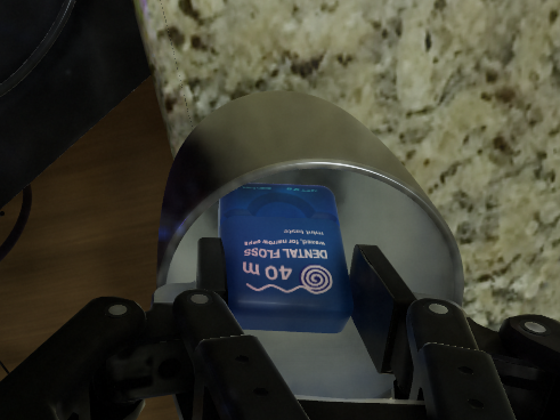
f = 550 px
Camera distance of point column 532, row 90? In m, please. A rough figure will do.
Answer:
around 0.25 m
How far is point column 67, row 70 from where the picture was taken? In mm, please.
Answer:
around 328 mm
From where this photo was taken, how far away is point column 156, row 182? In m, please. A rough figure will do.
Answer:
around 1.10 m
